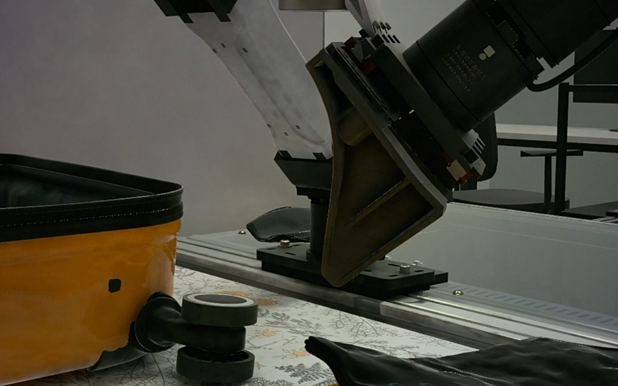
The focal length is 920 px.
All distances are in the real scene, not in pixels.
(1) dist the spot at (x=127, y=221) to the spot at (x=232, y=110)?
Solution: 62.6 centimeters
(2) What distance is the yellow luggage seen at (x=54, y=312) from the camera at?
Solution: 58.6 centimeters
(3) Work out how far the spot at (x=355, y=214) is from the camera's viewpoint.
Solution: 48.2 centimeters
(4) So is the spot at (x=303, y=240) further from the camera than 57 centimeters, would you say? (Y/N)
Solution: Y
(5) What's the distance to the spot at (x=89, y=92) from the camera position?
Solution: 107.8 centimeters
(6) I'd like the distance from the camera to the spot at (x=107, y=270).
Solution: 60.5 centimeters
(7) Okay, the spot at (x=200, y=95) versus the spot at (x=127, y=221): which one's closer to the camera?
Solution: The spot at (x=127, y=221)
